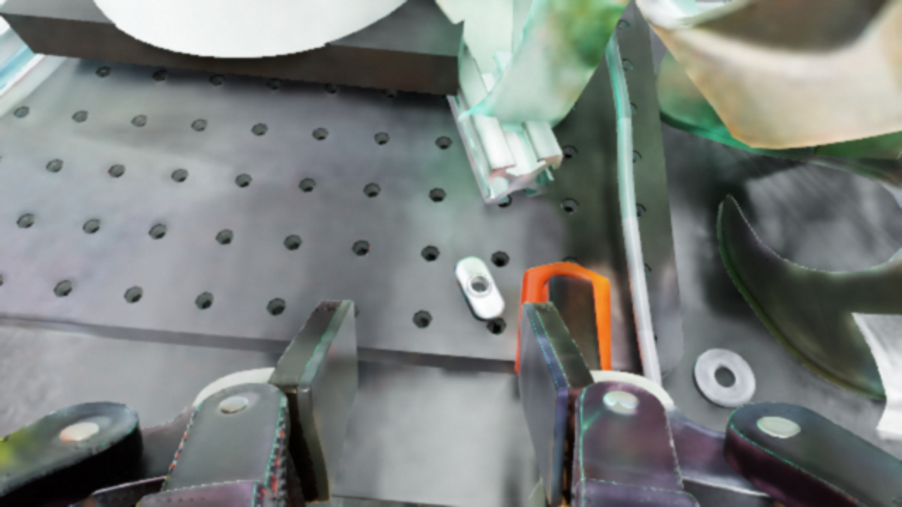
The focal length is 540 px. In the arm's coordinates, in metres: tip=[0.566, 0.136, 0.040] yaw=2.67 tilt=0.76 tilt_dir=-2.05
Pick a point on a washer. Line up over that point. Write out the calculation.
Washer: at (708, 366)
Spot straight below the gripper: (442, 404)
Offset right in the picture: about 0.092 m
Offset up in the picture: about 0.012 m
Picture right, in the arm's axes = (cos(yaw), sin(yaw)) = (cos(2.67), sin(2.67)) = (-0.891, 0.454)
Picture up, in the arm's axes = (-sin(yaw), cos(yaw)) = (-0.454, -0.891)
Move = offset right * picture right + offset up * picture up = 0.092 * (-0.891, 0.454) + 0.012 * (-0.454, -0.891) = (-0.087, 0.031) m
Target = tip + move = (0.566, 0.136) + (-0.087, 0.031) = (0.479, 0.167) m
Length of the move = sqrt((-0.087)^2 + 0.031^2) = 0.092 m
Lined up before moving (within 0.02 m)? 0.092 >= 0.02, so no
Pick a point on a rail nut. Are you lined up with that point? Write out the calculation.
Rail nut: at (486, 311)
Spot straight below the gripper: (442, 404)
Offset right in the picture: about 0.015 m
Offset up in the picture: about 0.028 m
Picture right, in the arm's axes = (cos(yaw), sin(yaw)) = (cos(2.67), sin(2.67)) = (-0.891, 0.454)
Picture up, in the arm's axes = (-sin(yaw), cos(yaw)) = (-0.454, -0.891)
Move = offset right * picture right + offset up * picture up = 0.015 * (-0.891, 0.454) + 0.028 * (-0.454, -0.891) = (-0.026, -0.018) m
Target = tip + move = (0.566, 0.136) + (-0.026, -0.018) = (0.540, 0.118) m
Length of the move = sqrt((-0.026)^2 + (-0.018)^2) = 0.032 m
Lined up (within 0.02 m)? 0.032 >= 0.02, so no
